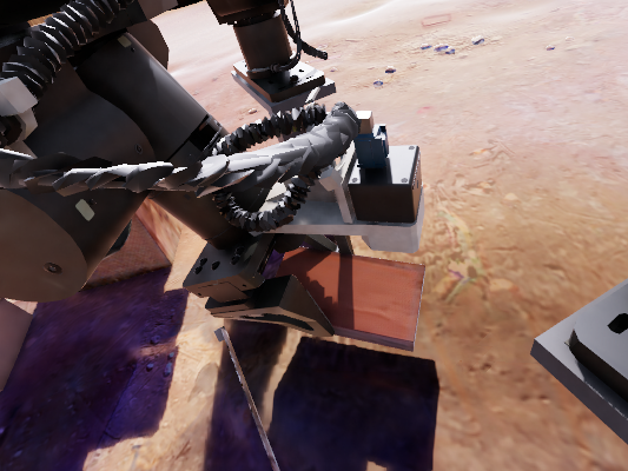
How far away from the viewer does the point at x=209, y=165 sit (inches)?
2.6 in

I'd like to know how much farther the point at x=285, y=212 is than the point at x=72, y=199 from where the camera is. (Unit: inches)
1.8 in

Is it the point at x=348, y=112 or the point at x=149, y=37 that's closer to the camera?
The point at x=348, y=112

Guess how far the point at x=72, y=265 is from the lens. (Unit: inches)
4.6 in

